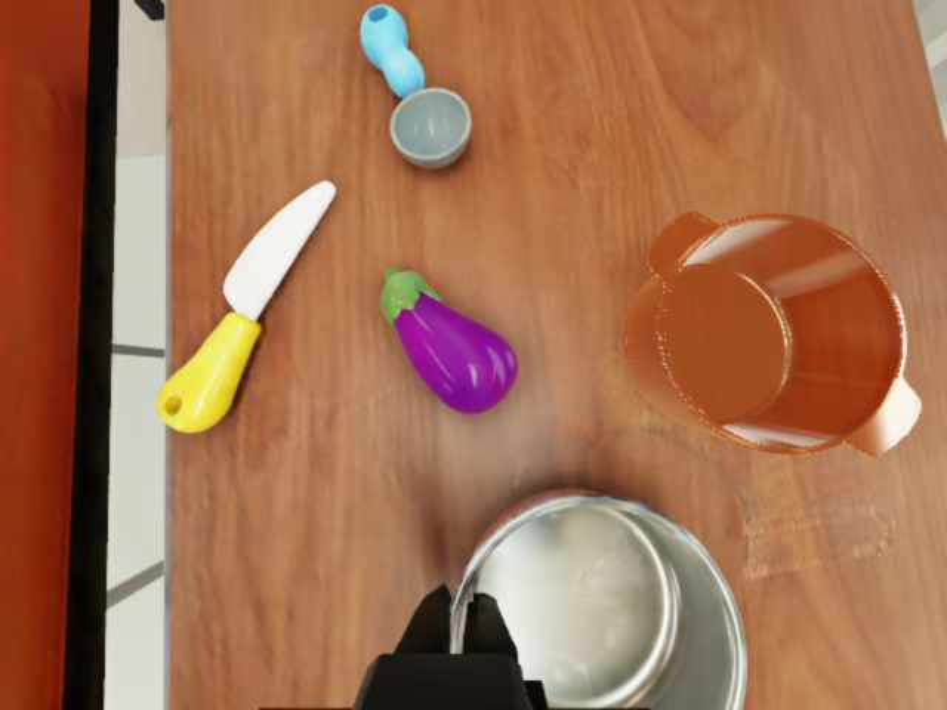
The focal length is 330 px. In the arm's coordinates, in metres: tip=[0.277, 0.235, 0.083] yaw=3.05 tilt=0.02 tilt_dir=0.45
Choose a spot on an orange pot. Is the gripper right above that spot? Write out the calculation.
Orange pot: pixel (752, 290)
Going straight down, the gripper lands at: (462, 580)
Error right in the image ~ 0.135 m
Error up in the image ~ 0.131 m
Image right, in the arm's axes = (cos(yaw), sin(yaw)) = (cos(3.05), sin(3.05)) = (-0.996, 0.091)
Image up, in the arm's axes = (-sin(yaw), cos(yaw)) = (-0.091, -0.996)
Move = error right * image right + error up * image up = 0.135 * (-0.996, 0.091) + 0.131 * (-0.091, -0.996) = (-0.146, -0.118) m
Goal = tip + move = (0.277, 0.235) + (-0.146, -0.118) = (0.131, 0.117) m
Length of the move = sqrt((-0.146)**2 + (-0.118)**2) = 0.188 m
Lined up (within 0.02 m)? 0.188 >= 0.02, so no
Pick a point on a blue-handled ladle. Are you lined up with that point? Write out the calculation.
Blue-handled ladle: pixel (431, 139)
Going straight down, the gripper lands at: (462, 580)
Error right in the image ~ -0.016 m
Error up in the image ~ 0.207 m
Image right, in the arm's axes = (cos(yaw), sin(yaw)) = (cos(3.05), sin(3.05)) = (-0.996, 0.091)
Image up, in the arm's axes = (-sin(yaw), cos(yaw)) = (-0.091, -0.996)
Move = error right * image right + error up * image up = -0.016 * (-0.996, 0.091) + 0.207 * (-0.091, -0.996) = (-0.003, -0.208) m
Goal = tip + move = (0.277, 0.235) + (-0.003, -0.208) = (0.274, 0.027) m
Length of the move = sqrt((-0.003)**2 + (-0.208)**2) = 0.208 m
Lined up (within 0.02 m)? 0.208 >= 0.02, so no
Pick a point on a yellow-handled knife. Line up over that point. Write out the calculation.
Yellow-handled knife: pixel (178, 403)
Going straight down, the gripper lands at: (462, 580)
Error right in the image ~ -0.124 m
Error up in the image ~ 0.078 m
Image right, in the arm's axes = (cos(yaw), sin(yaw)) = (cos(3.05), sin(3.05)) = (-0.996, 0.091)
Image up, in the arm's axes = (-sin(yaw), cos(yaw)) = (-0.091, -0.996)
Move = error right * image right + error up * image up = -0.124 * (-0.996, 0.091) + 0.078 * (-0.091, -0.996) = (0.116, -0.089) m
Goal = tip + move = (0.277, 0.235) + (0.116, -0.089) = (0.393, 0.146) m
Length of the move = sqrt(0.116**2 + (-0.089)**2) = 0.146 m
Lined up before moving (within 0.02 m)? 0.146 >= 0.02, so no
